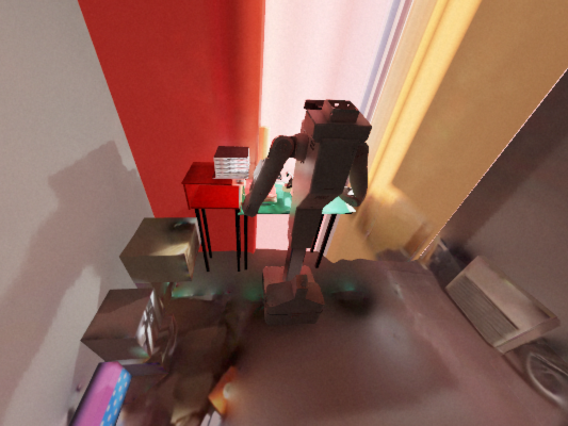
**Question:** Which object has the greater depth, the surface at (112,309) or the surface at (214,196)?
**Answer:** the surface at (214,196)

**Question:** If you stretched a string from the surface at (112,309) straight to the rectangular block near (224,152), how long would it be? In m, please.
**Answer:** 1.31 m

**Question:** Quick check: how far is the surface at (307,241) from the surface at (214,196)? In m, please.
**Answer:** 0.86 m

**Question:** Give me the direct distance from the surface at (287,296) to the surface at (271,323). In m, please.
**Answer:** 0.36 m

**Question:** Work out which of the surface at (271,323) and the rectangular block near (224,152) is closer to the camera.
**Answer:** the rectangular block near (224,152)

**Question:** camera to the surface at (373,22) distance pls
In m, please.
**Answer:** 1.39 m

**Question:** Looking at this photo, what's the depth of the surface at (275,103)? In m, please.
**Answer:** 1.63 m

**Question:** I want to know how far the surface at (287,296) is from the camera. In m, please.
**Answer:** 1.63 m

